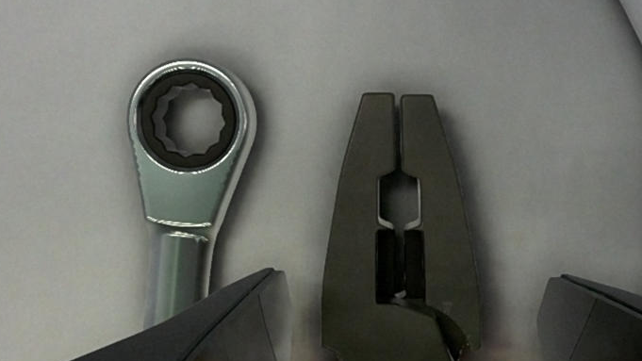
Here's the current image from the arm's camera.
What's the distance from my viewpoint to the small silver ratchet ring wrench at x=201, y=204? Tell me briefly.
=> Its depth is about 0.116 meters.
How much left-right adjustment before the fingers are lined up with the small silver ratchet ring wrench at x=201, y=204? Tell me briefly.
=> Just about 0.033 meters left.
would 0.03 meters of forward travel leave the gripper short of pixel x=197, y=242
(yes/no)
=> No
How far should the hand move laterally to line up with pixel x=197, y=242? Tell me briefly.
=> It comes to 0.034 meters left.
